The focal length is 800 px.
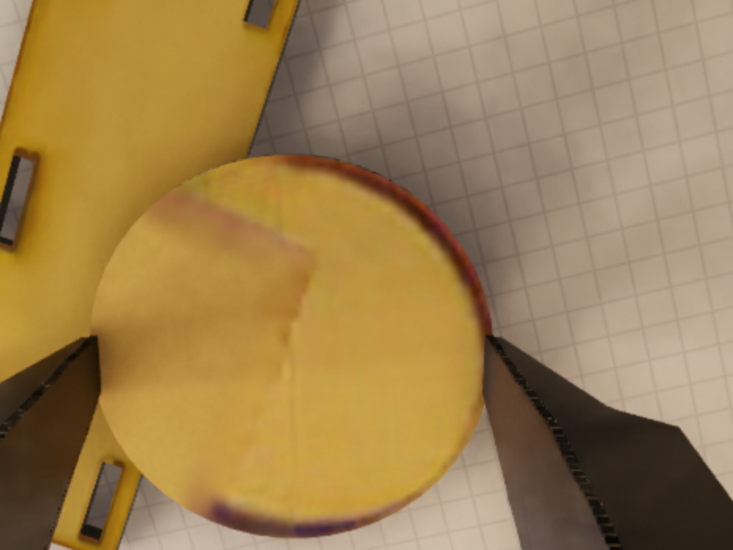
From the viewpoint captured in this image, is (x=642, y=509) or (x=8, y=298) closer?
(x=642, y=509)

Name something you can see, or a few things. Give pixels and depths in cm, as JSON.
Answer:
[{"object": "round wooden disc", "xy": [246, 312], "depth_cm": 11.0}]

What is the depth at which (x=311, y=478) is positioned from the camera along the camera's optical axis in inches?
4.57

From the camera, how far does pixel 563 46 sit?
114mm

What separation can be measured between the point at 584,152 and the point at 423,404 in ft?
0.141

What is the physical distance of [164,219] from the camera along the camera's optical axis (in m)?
0.106

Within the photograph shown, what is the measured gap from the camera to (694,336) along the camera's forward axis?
0.123 metres

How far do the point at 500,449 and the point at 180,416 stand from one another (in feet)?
0.146

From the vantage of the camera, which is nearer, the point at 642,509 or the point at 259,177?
the point at 642,509

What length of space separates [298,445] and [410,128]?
0.048 metres

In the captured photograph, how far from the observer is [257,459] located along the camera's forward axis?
0.115 metres

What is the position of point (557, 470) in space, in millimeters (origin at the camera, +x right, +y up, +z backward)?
(18, -19, -79)

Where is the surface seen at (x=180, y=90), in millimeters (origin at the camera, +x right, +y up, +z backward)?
(-26, 26, -111)

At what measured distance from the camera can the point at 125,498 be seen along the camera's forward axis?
0.406ft

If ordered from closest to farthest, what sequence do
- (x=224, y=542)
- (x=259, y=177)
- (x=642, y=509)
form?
(x=642, y=509) → (x=259, y=177) → (x=224, y=542)

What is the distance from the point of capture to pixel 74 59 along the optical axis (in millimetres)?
110

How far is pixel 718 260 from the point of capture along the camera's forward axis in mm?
120

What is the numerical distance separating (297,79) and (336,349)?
39 millimetres
